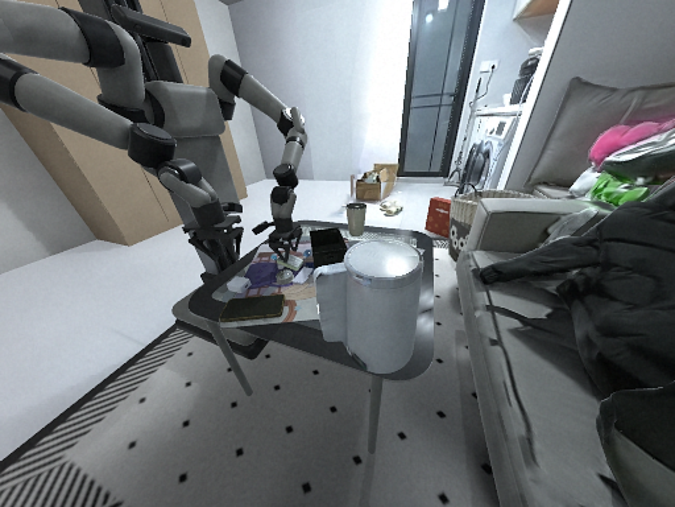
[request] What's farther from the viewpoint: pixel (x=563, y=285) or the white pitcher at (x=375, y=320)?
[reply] pixel (x=563, y=285)
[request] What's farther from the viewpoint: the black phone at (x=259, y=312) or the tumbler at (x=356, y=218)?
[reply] the tumbler
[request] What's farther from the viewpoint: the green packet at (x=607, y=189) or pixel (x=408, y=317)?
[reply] the green packet at (x=607, y=189)
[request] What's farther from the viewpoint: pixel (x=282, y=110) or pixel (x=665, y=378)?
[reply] pixel (x=282, y=110)
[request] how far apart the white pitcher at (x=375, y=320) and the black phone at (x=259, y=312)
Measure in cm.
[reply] 33.7 centimeters
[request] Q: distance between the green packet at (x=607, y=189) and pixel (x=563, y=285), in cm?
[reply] 55.3 centimeters
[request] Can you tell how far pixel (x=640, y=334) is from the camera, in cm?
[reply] 37.4 centimeters
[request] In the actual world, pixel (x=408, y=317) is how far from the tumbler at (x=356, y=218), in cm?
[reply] 56.1 centimeters
